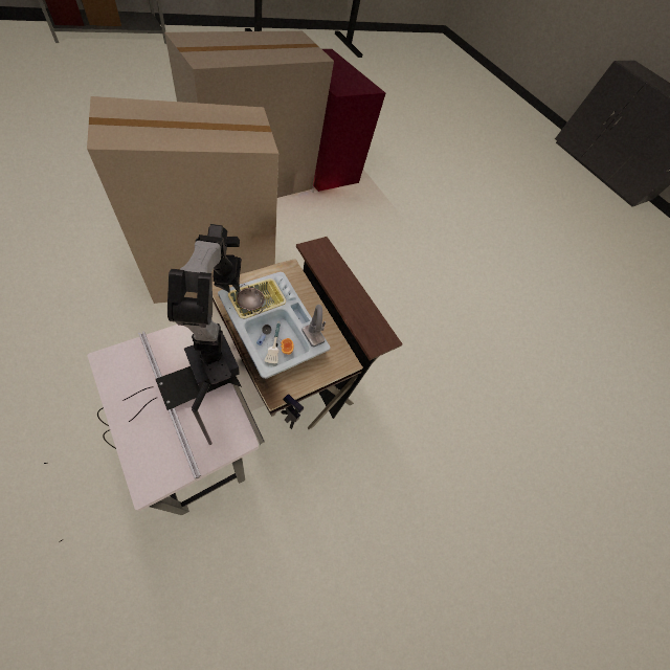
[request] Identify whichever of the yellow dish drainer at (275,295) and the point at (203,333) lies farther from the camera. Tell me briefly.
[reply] The yellow dish drainer at (275,295).
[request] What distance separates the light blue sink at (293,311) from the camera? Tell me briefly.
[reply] Close to 127.8 centimeters.
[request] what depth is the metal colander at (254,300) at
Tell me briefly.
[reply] About 128.9 centimeters from the camera.
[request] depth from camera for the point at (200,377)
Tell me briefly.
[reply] Approximately 112.1 centimeters.
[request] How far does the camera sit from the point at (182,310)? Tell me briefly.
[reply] 78.6 centimeters or so.
